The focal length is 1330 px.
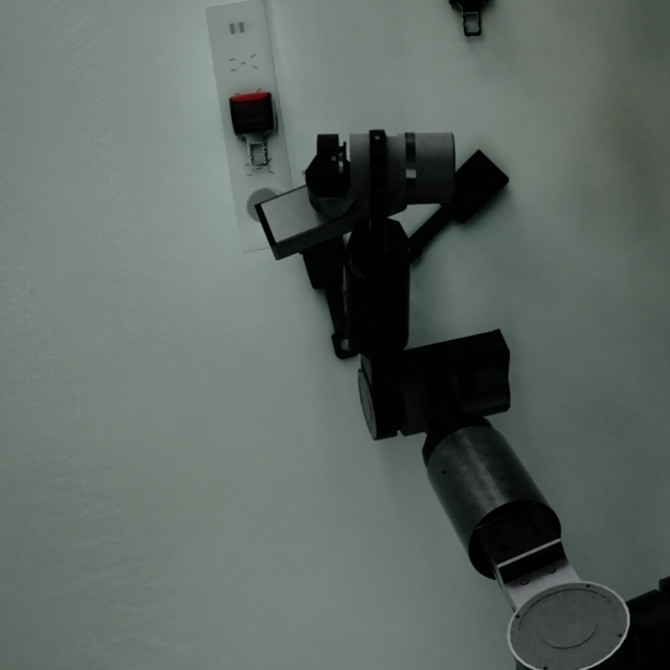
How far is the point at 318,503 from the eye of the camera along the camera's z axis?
1.479m

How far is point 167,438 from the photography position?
1.491 meters

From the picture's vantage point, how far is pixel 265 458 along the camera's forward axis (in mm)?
1486

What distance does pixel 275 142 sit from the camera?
1528mm

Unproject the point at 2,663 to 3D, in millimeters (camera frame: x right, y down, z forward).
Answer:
(-366, 361, 1463)

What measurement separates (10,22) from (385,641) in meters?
0.830

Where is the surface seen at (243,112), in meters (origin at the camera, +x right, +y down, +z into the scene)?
(-0.104, -0.251, 1.503)

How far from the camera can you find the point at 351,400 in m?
1.493

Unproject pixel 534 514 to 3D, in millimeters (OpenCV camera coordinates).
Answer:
(170, 154, 1137)

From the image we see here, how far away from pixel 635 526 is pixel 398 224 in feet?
1.602

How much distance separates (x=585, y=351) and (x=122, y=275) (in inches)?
20.91

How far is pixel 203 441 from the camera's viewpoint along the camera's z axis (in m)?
1.490

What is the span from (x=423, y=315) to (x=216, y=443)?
27.4 cm

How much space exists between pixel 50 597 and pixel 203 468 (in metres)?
0.220

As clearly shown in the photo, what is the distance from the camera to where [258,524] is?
4.847 ft

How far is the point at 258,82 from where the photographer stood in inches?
60.54

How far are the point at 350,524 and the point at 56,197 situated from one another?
0.501m

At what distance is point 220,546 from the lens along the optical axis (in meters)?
1.475
